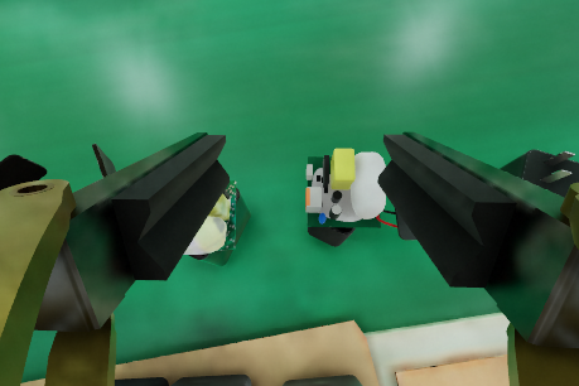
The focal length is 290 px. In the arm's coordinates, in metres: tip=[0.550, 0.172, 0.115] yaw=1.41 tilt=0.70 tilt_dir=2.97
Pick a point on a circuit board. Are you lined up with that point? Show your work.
Circuit board: at (357, 206)
Where the gripper would land, going straight down: (299, 220)
Error right in the image ≈ 0.034 m
Error up in the image ≈ -0.007 m (measured in the arm's xy plane; from this camera angle, the point appears above the landing spot)
Image right, in the arm's axes = (cos(yaw), sin(yaw)) = (cos(1.41), sin(1.41)) = (0.160, 0.987)
Image up, in the arm's axes = (-sin(yaw), cos(yaw)) = (-0.987, 0.160)
Move = error right × image right + error up × image up = 0.034 × (0.160, 0.987) + (-0.007) × (-0.987, 0.160) = (0.012, 0.032) m
New position = tip + move = (0.550, 0.172) + (0.012, 0.032) = (0.562, 0.204) m
Distance to move = √(0.012² + 0.032²) = 0.034 m
Lined up (within 0.02 m)? 0.034 ≥ 0.02, so no
